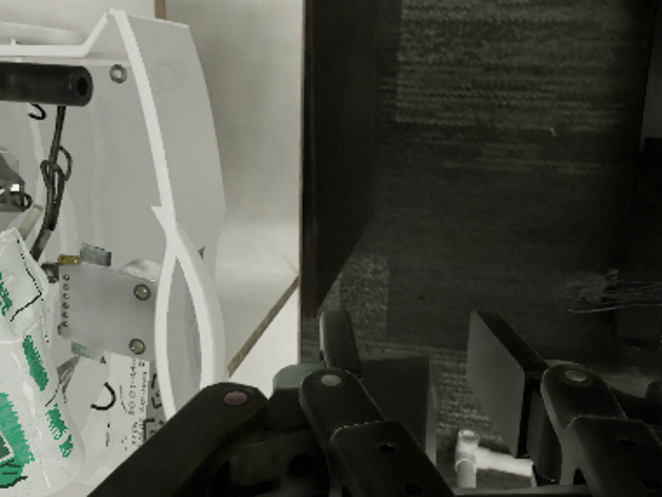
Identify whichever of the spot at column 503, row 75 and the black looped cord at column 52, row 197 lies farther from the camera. the spot at column 503, row 75
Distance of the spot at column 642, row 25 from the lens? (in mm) 989 mm
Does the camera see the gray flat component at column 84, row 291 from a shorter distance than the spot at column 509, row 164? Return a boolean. true
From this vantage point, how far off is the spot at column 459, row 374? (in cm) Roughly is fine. 121 cm
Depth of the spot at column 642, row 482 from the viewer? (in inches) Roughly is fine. 3 in
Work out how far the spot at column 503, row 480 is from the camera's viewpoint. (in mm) 1252 mm
